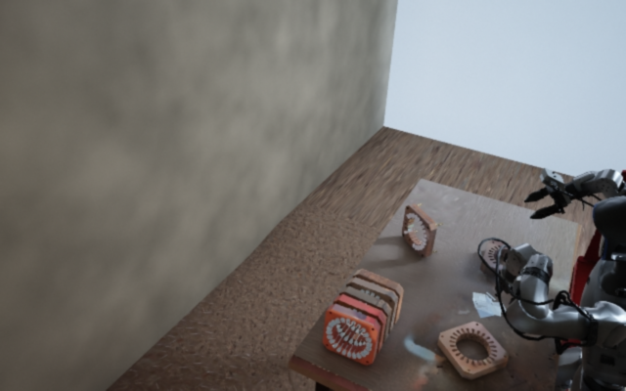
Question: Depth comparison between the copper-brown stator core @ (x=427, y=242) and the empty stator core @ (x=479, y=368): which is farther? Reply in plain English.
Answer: The copper-brown stator core is the farther one.

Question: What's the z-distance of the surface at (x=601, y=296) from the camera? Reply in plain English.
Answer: Approximately 43 inches.

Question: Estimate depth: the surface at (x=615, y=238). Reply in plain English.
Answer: That's 40 inches.

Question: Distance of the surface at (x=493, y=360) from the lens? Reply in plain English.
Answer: Close to 46 inches.

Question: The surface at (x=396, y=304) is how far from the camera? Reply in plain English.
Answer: Approximately 47 inches.

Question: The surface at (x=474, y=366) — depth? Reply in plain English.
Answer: Approximately 45 inches.

